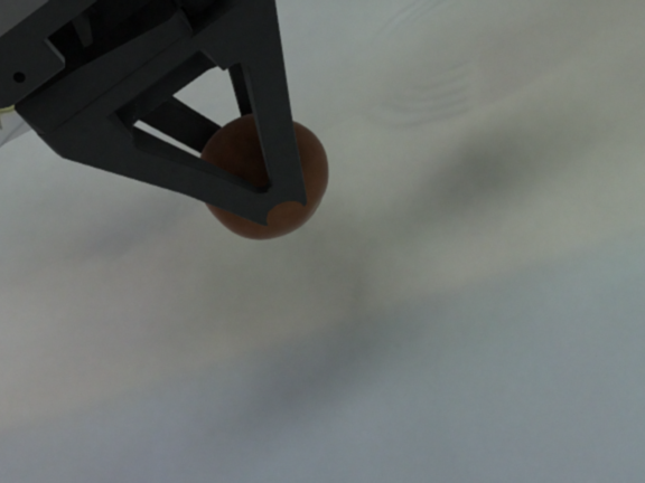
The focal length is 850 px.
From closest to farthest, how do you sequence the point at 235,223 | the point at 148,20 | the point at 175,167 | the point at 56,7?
the point at 56,7 → the point at 148,20 → the point at 175,167 → the point at 235,223

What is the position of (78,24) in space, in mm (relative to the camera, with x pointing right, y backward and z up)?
(-67, -233, 60)

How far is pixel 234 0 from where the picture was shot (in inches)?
8.06

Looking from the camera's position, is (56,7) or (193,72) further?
(193,72)

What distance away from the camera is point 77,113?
206 mm

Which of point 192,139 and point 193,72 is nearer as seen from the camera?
point 193,72

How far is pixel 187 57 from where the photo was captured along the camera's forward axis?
0.205 meters

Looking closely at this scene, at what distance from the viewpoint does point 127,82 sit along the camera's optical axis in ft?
0.672

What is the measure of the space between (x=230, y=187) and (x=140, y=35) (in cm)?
5.9

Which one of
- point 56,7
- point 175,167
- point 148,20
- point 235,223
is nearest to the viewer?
point 56,7

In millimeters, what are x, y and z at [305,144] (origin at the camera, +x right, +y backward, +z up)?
(-5, -262, 30)

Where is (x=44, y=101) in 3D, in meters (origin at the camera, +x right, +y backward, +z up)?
(-0.066, -0.203, 0.033)

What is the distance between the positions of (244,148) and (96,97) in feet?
0.198

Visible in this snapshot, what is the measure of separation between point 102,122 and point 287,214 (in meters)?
0.070

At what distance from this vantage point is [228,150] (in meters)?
0.259

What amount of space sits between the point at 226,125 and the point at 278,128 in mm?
35

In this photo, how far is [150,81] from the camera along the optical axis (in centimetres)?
20.6

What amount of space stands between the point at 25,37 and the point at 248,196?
0.087 metres

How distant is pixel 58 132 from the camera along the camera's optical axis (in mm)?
207

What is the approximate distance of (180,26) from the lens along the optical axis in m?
0.202

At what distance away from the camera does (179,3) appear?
0.840 feet
